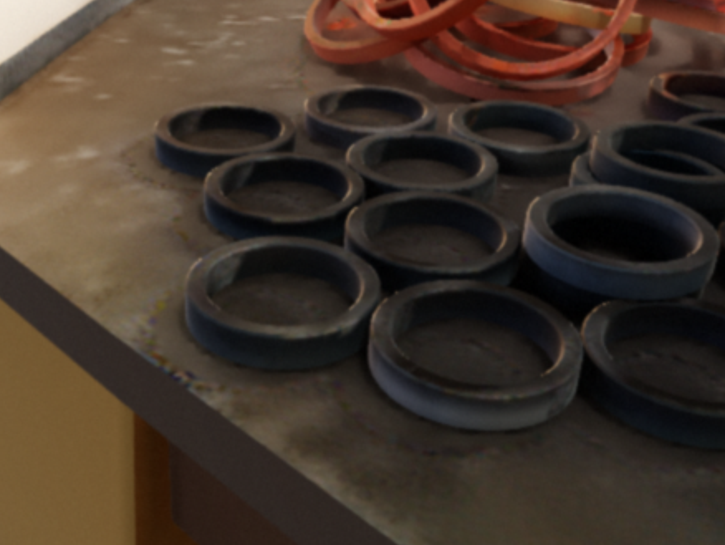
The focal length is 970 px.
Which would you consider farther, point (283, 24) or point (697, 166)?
point (283, 24)

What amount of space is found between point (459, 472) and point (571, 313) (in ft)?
0.122

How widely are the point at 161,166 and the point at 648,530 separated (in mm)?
102

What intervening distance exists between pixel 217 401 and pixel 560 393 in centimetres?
3.9

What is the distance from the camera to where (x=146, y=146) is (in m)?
0.173

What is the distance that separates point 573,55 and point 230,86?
0.071 m

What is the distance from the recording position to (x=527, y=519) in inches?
3.88

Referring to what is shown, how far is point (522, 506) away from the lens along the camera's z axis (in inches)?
3.95

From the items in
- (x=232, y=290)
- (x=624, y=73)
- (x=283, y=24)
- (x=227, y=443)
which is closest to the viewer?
(x=227, y=443)

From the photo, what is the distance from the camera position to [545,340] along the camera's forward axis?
12.3 centimetres

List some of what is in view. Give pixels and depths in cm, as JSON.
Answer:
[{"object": "black ring", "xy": [292, 226], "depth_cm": 14.1}]

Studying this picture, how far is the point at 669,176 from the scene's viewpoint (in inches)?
5.84

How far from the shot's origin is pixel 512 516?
0.325 feet

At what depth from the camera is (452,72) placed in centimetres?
20.0

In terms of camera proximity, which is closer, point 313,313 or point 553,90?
point 313,313

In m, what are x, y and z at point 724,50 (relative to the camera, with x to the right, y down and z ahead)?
(0.089, -0.055, 0.243)

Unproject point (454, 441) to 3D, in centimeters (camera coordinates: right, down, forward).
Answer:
(1.0, 1.8, 10.8)

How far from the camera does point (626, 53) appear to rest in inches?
8.81
